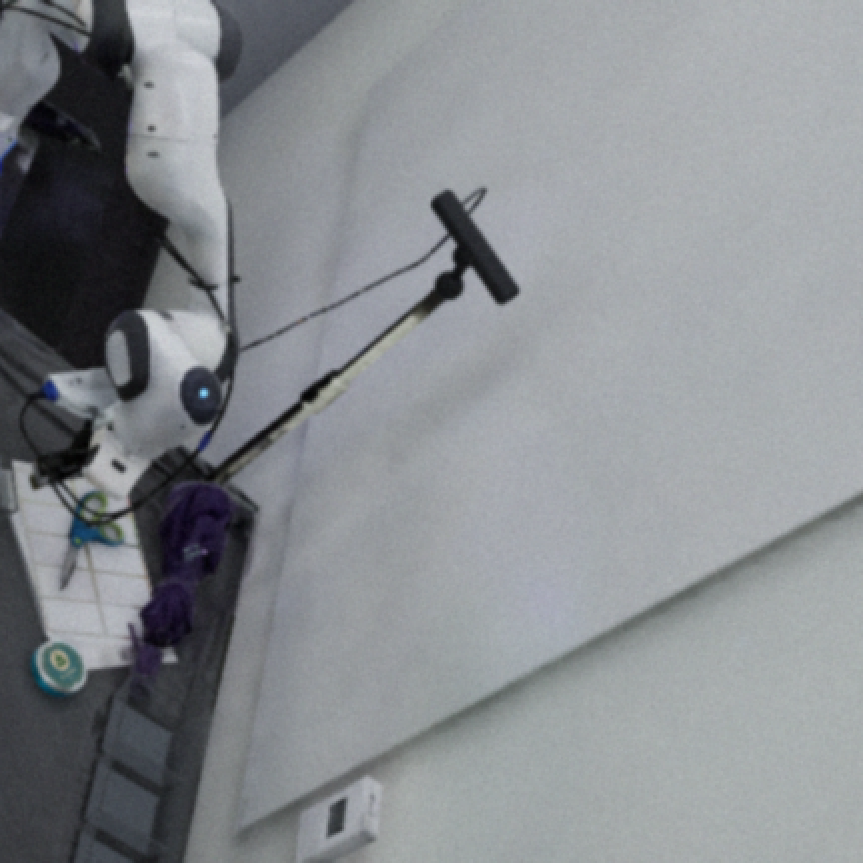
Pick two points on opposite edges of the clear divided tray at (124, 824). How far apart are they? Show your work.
Physical span ~ 13.2 cm
Edge pixels: (95, 765), (189, 788)
Span in the image = sqrt((189 - 95)**2 + (788 - 765)**2) = 97 px
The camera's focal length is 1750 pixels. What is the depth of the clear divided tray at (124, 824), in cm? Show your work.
Depth = focal length * physical span / span in the image = 1750 * 13.2 / 97 = 238.1 cm
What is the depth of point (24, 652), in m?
2.345
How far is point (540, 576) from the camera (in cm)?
205.8
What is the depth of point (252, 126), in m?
4.158
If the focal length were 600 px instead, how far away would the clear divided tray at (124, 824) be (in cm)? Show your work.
Depth = focal length * physical span / span in the image = 600 * 13.2 / 97 = 81.6 cm
